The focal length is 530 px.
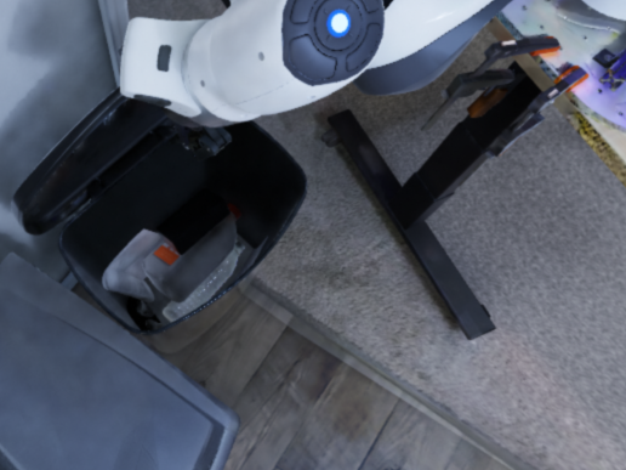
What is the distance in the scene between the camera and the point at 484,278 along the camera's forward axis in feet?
5.149

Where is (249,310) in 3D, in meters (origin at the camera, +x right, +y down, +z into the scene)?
(-0.197, 0.191, 1.398)

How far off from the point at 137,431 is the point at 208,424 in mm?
94

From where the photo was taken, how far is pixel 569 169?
5.745 ft

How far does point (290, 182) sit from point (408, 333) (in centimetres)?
67.7

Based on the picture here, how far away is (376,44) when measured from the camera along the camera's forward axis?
0.345m

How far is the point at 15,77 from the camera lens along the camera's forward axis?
65.8cm

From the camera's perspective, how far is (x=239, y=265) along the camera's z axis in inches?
49.44

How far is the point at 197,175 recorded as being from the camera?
106.6cm

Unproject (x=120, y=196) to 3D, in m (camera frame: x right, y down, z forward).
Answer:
(-0.346, -0.070, 0.860)

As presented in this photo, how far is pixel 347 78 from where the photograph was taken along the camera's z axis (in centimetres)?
34.2

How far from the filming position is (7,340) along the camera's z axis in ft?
2.116
